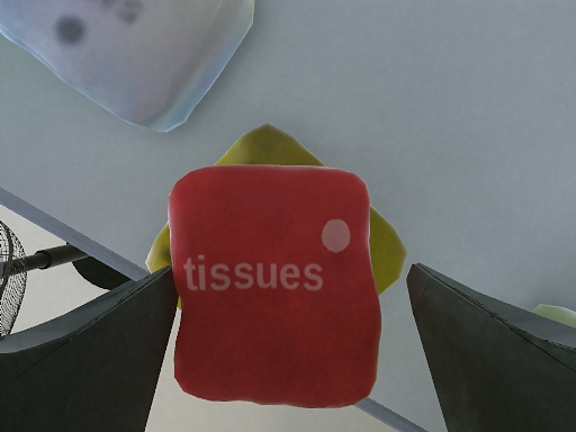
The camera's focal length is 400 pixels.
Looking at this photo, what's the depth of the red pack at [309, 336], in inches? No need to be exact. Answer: 5 inches
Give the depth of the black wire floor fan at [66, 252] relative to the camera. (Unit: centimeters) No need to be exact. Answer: 102 centimeters
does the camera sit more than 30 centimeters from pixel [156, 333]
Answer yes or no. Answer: no
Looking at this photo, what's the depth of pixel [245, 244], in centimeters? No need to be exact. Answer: 13 centimeters
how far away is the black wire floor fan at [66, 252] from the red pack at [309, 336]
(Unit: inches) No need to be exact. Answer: 42 inches
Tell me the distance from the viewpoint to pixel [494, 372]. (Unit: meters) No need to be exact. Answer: 0.09 meters
